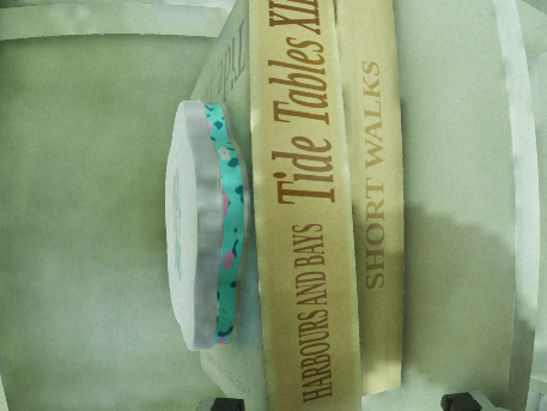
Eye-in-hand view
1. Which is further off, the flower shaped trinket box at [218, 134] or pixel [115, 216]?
Pixel [115, 216]
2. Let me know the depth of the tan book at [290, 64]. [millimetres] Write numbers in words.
One hundred fifty-five millimetres
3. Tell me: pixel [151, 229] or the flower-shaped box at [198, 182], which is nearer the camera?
The flower-shaped box at [198, 182]
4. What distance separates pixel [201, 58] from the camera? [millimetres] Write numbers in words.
Two hundred ninety-two millimetres
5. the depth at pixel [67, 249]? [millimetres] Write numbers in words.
Two hundred sixty-three millimetres
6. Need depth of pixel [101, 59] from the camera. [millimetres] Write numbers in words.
Two hundred sixty-three millimetres
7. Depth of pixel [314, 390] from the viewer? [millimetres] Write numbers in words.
One hundred thirty-eight millimetres
